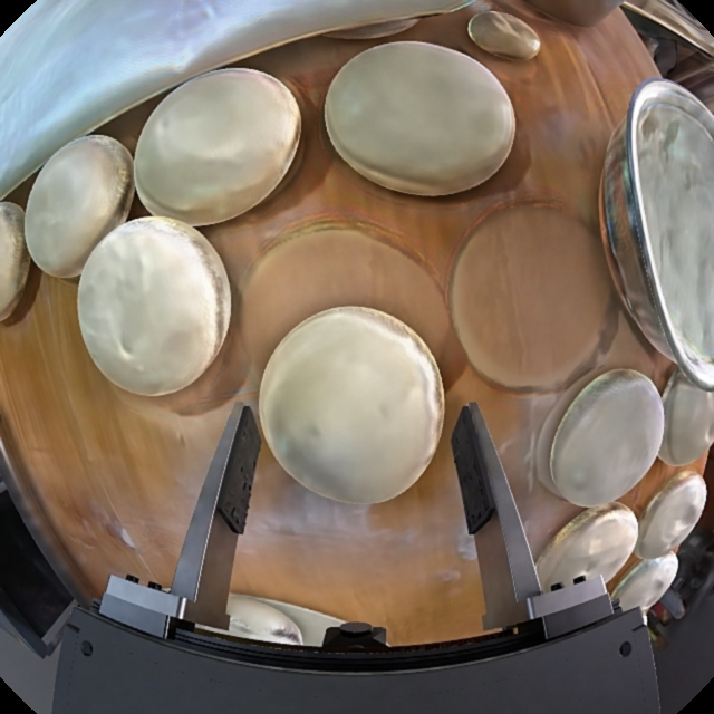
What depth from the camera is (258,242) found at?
6.46 inches

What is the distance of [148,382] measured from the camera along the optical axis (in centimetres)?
14.6

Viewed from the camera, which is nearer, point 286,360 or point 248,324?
point 286,360

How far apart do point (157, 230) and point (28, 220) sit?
0.121 metres

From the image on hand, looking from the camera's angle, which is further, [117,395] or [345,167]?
[117,395]

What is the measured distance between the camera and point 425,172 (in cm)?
13.8

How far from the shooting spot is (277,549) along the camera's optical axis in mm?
199

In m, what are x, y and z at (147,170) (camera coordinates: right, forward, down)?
(-0.109, 0.128, -0.097)

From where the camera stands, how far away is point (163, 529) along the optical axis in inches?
7.78

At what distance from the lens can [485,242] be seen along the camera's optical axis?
0.541 ft

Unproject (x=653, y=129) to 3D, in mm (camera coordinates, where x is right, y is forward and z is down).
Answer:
(190, 113, -145)

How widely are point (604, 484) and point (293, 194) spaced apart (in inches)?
10.08

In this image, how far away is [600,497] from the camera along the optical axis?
0.538ft

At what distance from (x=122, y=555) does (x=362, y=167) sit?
34.9 centimetres

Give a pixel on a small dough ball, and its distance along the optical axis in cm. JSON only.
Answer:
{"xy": [490, 26], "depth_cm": 12.1}

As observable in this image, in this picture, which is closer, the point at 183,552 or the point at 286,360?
the point at 183,552

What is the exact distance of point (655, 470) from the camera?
196 millimetres

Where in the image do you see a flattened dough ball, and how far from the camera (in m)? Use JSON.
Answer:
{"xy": [615, 405], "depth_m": 0.154}

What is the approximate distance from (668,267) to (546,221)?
97mm
